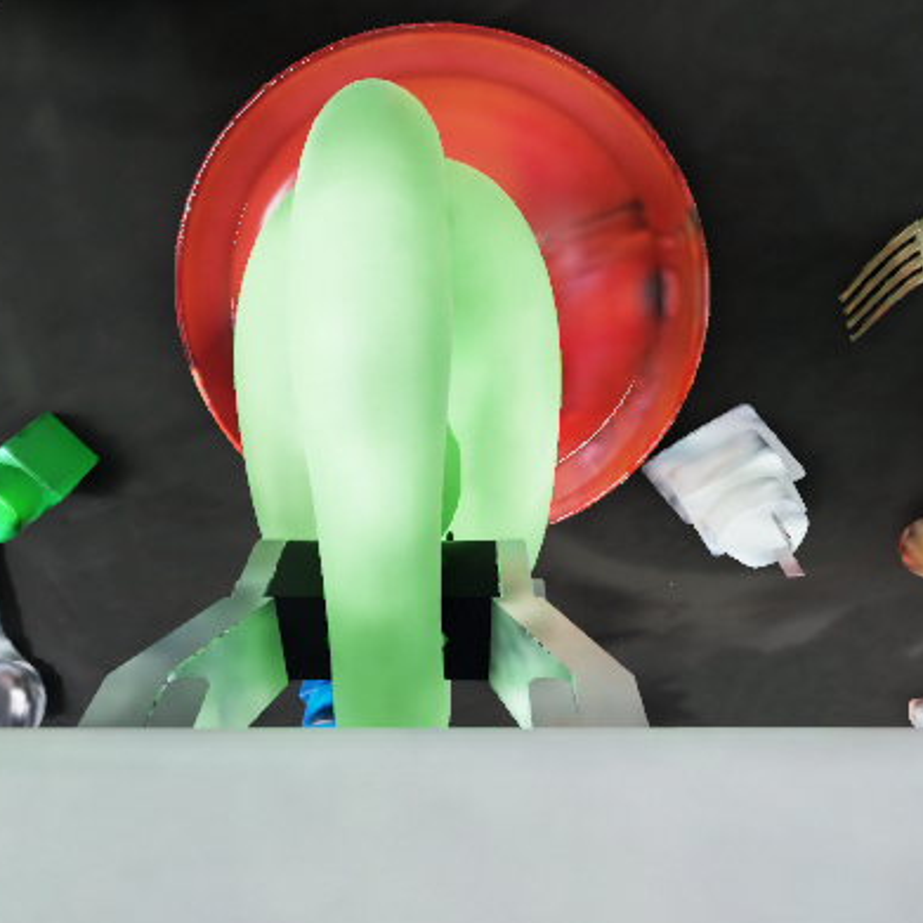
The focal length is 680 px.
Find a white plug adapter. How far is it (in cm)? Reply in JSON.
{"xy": [728, 478], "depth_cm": 28.3}
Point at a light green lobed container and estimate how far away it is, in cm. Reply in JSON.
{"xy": [352, 447], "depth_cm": 8.0}
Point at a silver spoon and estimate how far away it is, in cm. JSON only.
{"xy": [5, 690], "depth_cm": 39.4}
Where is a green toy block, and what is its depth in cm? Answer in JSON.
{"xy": [38, 482], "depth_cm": 28.2}
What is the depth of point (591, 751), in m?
0.068
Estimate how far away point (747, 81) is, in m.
0.232
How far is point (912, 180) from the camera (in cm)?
24.7
